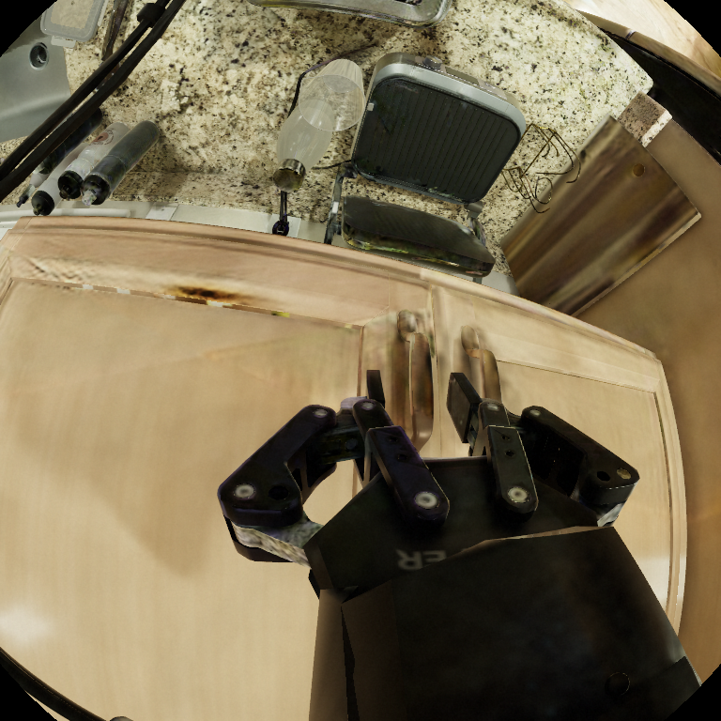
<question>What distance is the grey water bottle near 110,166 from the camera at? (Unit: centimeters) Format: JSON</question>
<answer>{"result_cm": 40.5}</answer>
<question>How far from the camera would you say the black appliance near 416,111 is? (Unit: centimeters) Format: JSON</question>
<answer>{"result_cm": 44.1}</answer>
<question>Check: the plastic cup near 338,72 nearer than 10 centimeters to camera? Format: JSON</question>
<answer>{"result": false}</answer>
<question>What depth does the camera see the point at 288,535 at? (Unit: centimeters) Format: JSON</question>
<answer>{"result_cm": 7.6}</answer>
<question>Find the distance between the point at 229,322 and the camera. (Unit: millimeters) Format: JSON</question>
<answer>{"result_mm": 205}</answer>
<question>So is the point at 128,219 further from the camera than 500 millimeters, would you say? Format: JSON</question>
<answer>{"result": false}</answer>
